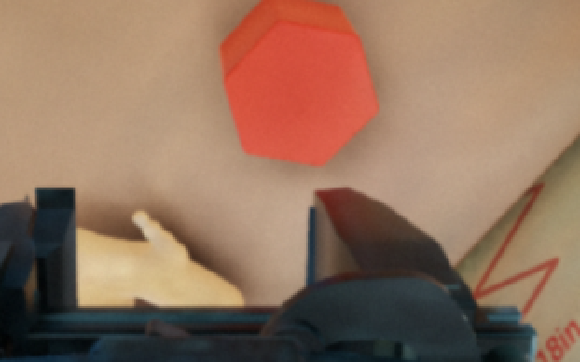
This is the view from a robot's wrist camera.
By my estimate, point <372, 49> is 9.1in from the camera.
By my estimate, point <262, 161> is 9.5in from the camera.
Of point <491, 361> and point <498, 293>, the camera is closer to point <491, 361>.
From the lens, point <541, 40> is about 9.3in away.
Along the camera's viewing axis, point <112, 275> is 9.1in out.
The distance from the camera to point <291, 331> is 4.9in.
In the real scene, point <112, 275> and point <372, 49> are separated by 3.3in, point to point.
